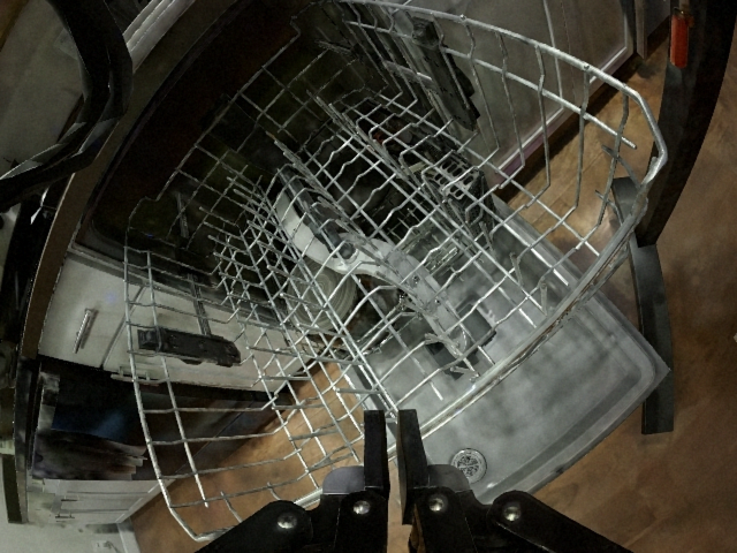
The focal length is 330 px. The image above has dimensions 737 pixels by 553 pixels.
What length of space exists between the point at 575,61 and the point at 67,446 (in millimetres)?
1161

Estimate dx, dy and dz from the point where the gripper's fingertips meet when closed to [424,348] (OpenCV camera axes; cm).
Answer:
(12.5, 11.5, 65.6)

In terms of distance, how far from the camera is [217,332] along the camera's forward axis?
71.6cm

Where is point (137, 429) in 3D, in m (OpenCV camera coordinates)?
(-0.682, 0.451, 0.740)

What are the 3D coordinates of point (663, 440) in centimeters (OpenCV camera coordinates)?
(73.8, 41.0, 51.9)

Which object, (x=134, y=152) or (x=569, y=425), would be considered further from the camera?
(x=134, y=152)

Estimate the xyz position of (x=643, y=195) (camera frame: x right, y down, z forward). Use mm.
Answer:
(148, -44, 132)

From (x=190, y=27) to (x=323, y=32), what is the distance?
17.41 inches

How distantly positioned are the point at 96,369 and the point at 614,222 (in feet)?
4.62

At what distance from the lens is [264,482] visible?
1.09 meters

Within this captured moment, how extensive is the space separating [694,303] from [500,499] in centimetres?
96.8

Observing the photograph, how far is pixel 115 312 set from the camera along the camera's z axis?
51.3 cm

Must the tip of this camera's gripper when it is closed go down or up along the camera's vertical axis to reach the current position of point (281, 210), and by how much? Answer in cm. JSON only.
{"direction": "up", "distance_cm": 17.6}

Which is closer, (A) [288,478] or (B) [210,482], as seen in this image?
(A) [288,478]

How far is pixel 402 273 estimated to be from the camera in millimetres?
414

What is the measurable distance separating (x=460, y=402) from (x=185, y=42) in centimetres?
46.7

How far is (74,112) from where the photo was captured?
614mm

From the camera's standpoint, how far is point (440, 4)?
0.41 metres

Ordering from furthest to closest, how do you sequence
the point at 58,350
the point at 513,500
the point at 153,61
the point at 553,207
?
the point at 553,207, the point at 58,350, the point at 153,61, the point at 513,500

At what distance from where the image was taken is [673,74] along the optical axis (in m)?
0.25

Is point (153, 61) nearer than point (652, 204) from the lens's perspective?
Yes

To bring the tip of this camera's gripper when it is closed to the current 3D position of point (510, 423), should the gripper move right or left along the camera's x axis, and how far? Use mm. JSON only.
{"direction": "right", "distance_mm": 288}

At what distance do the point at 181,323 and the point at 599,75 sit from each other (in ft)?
2.54

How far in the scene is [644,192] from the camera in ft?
0.43

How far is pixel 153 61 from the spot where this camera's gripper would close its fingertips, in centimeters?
45.4

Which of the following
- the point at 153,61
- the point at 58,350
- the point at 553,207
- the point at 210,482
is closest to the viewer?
the point at 153,61

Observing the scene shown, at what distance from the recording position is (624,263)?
0.71 metres
